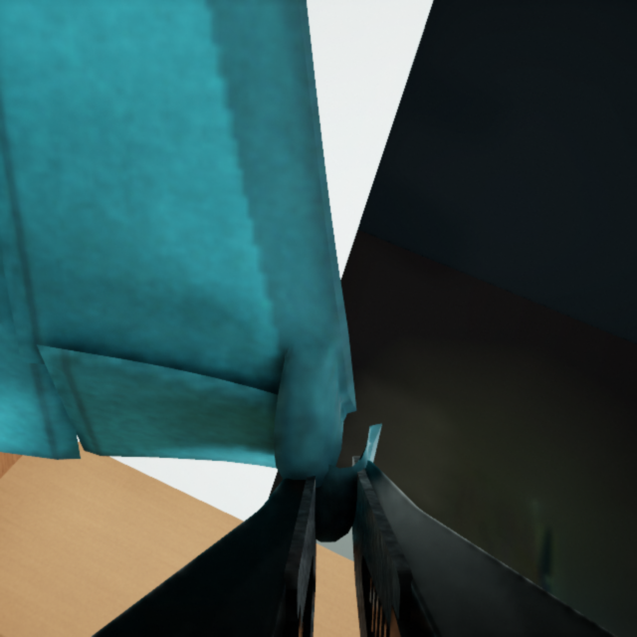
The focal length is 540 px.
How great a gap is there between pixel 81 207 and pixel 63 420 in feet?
0.217

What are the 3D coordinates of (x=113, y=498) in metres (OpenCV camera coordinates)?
(-0.312, 0.274, 0.826)

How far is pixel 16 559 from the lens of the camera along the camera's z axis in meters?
0.744

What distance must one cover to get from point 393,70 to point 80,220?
1.331ft

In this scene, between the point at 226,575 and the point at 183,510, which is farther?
the point at 183,510

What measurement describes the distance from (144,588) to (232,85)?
31.67 inches

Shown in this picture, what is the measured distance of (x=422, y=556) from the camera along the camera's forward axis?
0.074 metres

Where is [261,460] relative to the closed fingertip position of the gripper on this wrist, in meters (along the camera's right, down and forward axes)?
(-0.019, -0.001, 0.018)

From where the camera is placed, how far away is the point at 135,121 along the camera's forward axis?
9.8cm

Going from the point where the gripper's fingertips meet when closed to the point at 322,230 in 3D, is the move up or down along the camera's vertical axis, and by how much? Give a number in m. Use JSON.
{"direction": "up", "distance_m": 0.056}

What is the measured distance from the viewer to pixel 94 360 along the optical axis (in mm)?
114

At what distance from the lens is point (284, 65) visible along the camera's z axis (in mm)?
93

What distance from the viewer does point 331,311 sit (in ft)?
0.358

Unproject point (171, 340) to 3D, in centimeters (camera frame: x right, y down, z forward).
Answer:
(-3.2, 0.5, 11.6)

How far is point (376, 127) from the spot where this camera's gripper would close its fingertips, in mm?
407

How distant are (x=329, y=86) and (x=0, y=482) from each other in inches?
29.34

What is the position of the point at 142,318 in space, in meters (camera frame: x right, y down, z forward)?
(-0.037, 0.000, 0.114)

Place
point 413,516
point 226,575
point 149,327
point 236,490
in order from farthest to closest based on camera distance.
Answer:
point 236,490, point 149,327, point 413,516, point 226,575

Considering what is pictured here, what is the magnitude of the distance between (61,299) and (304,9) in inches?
2.90

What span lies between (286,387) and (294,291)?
20 mm

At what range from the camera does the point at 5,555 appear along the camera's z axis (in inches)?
29.33

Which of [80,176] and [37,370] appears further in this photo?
[37,370]

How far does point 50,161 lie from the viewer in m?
0.101

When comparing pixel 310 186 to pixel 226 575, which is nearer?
pixel 226 575

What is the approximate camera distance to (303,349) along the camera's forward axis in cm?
11.1

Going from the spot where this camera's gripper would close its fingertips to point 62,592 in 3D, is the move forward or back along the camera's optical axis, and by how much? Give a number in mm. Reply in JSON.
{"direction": "forward", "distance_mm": 597}

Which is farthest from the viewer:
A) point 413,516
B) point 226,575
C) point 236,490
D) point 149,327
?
point 236,490
